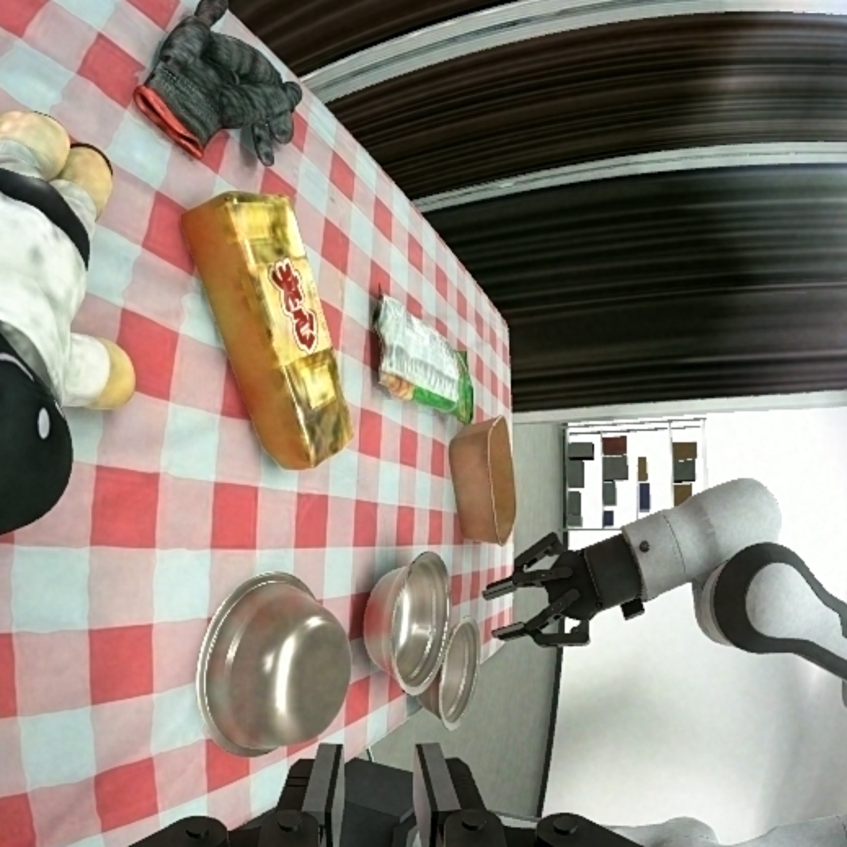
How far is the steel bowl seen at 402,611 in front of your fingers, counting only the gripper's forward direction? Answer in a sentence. Ignoring sideways offset, the steel bowl seen at 402,611 is ahead of the fingertips along the tool axis by 37.4cm.
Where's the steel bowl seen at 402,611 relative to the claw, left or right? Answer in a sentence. From the hand's current position, the steel bowl seen at 402,611 is to the right.
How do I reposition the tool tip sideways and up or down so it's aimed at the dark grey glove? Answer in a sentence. The in-plane displacement between the gripper axis and the dark grey glove amounts to 9.4cm left and 35.2cm up.
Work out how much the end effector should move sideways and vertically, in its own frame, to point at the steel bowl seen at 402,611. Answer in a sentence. To center the steel bowl seen at 402,611 on the tool axis, the gripper moves 2.8cm right and 4.2cm down.
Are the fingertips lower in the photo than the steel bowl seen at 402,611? Yes.
